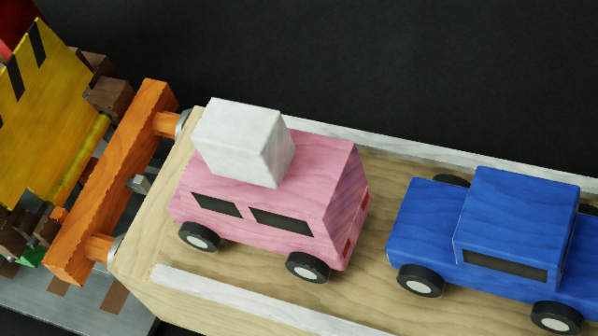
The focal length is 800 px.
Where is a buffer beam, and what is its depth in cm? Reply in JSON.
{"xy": [95, 228], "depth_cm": 31.6}
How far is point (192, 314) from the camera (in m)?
0.30
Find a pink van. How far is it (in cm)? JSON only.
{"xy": [306, 205], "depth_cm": 23.8}
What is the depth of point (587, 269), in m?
0.23
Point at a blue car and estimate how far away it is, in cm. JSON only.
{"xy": [520, 261], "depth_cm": 22.2}
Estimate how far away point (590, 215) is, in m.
0.24
